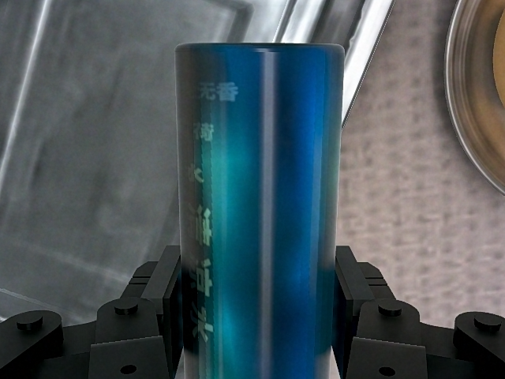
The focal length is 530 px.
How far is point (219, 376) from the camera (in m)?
0.13
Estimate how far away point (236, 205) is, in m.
0.12
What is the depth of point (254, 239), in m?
0.12
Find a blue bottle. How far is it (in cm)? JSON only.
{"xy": [248, 287], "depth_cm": 11.9}
